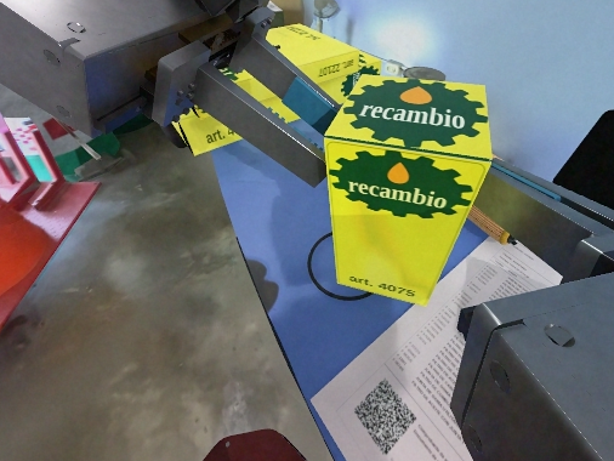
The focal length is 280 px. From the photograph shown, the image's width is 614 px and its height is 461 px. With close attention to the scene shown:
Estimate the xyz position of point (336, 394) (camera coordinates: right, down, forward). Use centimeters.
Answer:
(2.6, 11.2, 20.3)

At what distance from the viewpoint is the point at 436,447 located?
178 mm

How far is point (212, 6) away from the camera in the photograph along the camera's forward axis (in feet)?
0.40

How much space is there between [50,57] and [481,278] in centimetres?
30.3

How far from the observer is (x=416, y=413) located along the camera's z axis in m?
0.19

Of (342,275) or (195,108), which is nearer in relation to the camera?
(342,275)

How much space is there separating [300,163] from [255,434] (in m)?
1.04

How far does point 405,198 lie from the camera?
0.13 m

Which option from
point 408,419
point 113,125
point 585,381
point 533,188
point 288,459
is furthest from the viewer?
point 288,459

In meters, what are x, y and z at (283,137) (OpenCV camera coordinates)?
(-0.009, -0.051, 0.145)

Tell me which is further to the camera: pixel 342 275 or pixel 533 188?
pixel 342 275

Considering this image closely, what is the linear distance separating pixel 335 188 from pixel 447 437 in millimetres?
176

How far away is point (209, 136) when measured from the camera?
0.39 meters

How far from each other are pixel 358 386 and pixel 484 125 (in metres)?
0.19

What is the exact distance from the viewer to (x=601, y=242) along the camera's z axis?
0.213ft

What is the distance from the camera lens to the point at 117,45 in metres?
0.10

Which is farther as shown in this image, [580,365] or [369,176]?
[369,176]

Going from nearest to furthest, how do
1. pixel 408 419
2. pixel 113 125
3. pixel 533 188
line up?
pixel 533 188 → pixel 113 125 → pixel 408 419

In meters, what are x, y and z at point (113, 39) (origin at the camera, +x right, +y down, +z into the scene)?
(-0.067, -0.070, 0.104)

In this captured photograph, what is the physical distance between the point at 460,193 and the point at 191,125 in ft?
1.14

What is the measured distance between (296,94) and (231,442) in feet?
3.54

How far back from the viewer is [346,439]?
188mm

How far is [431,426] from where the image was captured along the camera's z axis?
0.18 m
